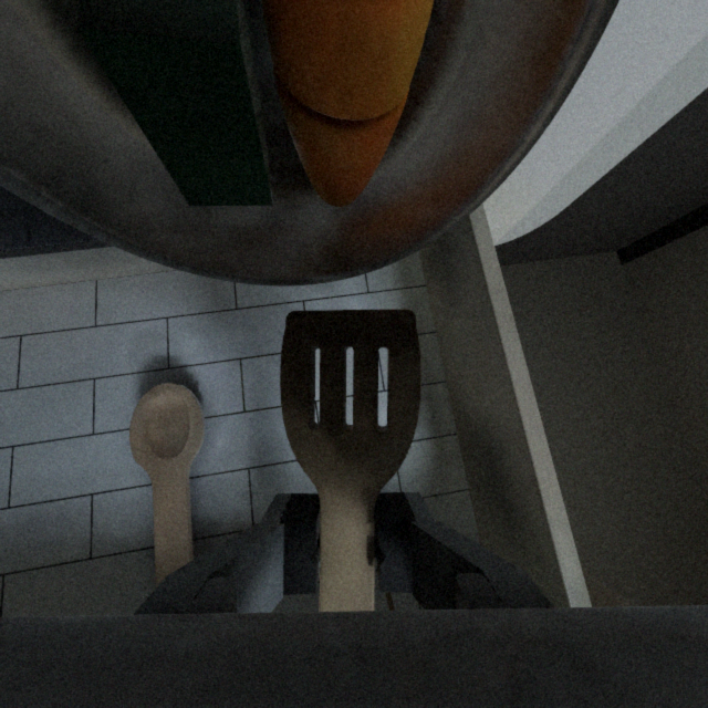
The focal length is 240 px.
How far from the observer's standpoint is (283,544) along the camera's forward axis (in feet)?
0.203

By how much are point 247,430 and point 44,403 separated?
0.445 ft

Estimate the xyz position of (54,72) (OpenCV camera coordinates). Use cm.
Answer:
(-7.4, -7.0, 6.0)

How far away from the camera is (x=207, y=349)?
174 millimetres

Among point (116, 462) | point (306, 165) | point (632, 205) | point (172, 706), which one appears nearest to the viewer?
point (172, 706)

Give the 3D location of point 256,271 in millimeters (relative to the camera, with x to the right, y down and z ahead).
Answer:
(-42, -36, 106)

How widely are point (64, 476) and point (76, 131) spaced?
200 mm

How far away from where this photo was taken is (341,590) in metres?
0.068

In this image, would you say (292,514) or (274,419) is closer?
(292,514)

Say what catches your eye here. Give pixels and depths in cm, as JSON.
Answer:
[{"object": "wooden slotted spatula", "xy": [344, 520], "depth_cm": 6.9}, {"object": "wooden spoon", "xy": [163, 450], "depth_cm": 14.1}, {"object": "green block", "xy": [167, 63], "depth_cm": 4.6}]

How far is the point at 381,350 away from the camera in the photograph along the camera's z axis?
179 millimetres

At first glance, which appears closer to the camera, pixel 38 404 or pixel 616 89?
pixel 616 89

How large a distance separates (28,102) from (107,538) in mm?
213

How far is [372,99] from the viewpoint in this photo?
0.187ft

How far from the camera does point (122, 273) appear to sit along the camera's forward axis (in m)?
0.177

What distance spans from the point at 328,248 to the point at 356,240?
1.4 centimetres

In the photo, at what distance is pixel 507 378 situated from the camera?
111 millimetres

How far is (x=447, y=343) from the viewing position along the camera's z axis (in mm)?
166
